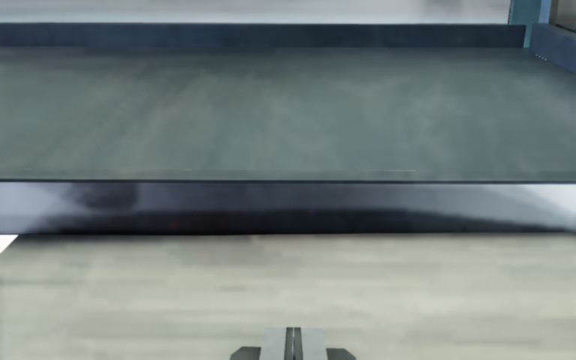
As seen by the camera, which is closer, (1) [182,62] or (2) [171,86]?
(2) [171,86]

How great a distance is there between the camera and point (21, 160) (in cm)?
28.3

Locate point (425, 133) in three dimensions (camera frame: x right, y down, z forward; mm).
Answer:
(68, -23, 321)

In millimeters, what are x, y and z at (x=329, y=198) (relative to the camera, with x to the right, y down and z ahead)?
(15, 7, 241)

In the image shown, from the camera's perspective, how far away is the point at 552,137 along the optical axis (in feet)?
1.03

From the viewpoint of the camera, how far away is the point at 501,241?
0.24 metres

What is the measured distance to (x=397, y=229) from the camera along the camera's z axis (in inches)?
9.64

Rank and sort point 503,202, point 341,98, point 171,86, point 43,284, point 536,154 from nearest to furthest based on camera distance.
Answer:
point 43,284
point 503,202
point 536,154
point 341,98
point 171,86

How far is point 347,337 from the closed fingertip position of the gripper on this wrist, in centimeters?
4.0

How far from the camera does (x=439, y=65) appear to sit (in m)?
0.48

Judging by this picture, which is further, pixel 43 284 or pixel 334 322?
pixel 43 284

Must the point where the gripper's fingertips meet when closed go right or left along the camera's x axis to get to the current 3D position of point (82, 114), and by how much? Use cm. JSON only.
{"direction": "left", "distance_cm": 11.3}

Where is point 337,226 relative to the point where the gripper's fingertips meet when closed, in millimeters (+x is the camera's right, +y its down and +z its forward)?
(17, -28, 96)

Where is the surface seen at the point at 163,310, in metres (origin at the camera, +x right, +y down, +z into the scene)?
(-0.038, 0.040, 0.200)

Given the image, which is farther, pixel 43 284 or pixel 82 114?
pixel 82 114

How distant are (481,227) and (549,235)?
2.5 cm

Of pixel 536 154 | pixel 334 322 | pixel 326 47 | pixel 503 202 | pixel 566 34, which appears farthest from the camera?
pixel 326 47

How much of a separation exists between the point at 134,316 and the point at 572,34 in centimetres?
40.0

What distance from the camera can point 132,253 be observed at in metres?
0.23

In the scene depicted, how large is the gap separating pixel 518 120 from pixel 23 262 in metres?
0.25

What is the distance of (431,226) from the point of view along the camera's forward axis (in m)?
0.24

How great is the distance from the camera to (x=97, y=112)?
35.8 centimetres

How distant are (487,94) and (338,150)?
0.15 metres

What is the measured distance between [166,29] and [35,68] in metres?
0.12

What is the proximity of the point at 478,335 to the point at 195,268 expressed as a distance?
95 mm

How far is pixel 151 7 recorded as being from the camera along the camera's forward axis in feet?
2.31
